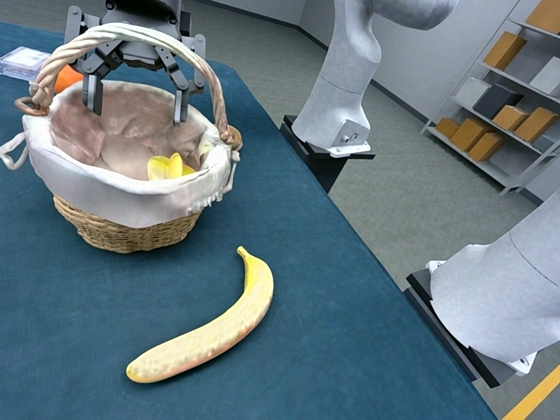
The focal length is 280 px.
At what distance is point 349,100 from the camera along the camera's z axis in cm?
61.9

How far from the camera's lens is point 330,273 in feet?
1.39

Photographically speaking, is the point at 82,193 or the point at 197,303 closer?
the point at 82,193

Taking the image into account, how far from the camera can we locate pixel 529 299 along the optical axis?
0.34 meters

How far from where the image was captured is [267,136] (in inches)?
26.10

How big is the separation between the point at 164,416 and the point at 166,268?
0.495 feet

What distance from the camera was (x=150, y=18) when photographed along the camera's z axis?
0.31 m

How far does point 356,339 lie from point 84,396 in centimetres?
28.8

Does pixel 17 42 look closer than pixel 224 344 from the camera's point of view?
No

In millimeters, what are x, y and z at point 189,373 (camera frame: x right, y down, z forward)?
(-88, 158, 274)

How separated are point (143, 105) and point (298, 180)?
0.30 meters

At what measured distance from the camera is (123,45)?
0.31 metres

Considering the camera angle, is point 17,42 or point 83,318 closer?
point 83,318

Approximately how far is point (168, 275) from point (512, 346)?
45.1 cm

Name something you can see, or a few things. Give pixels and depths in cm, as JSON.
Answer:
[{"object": "cloth lined basket", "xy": [145, 216], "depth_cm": 26.8}, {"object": "yellow banana", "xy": [229, 327], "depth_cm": 27.5}]

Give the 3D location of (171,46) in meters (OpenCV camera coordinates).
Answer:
(-0.105, -0.158, 0.273)

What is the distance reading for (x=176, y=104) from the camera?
1.062 ft

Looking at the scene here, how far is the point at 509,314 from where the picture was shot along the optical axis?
0.35m
